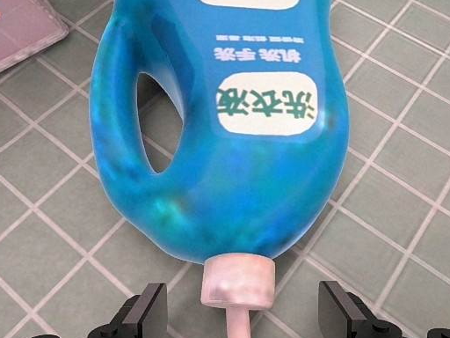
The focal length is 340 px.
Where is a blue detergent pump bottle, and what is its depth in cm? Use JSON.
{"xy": [238, 135], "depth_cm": 14.3}
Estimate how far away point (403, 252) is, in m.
0.198
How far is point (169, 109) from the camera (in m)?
0.233
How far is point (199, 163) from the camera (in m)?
0.141
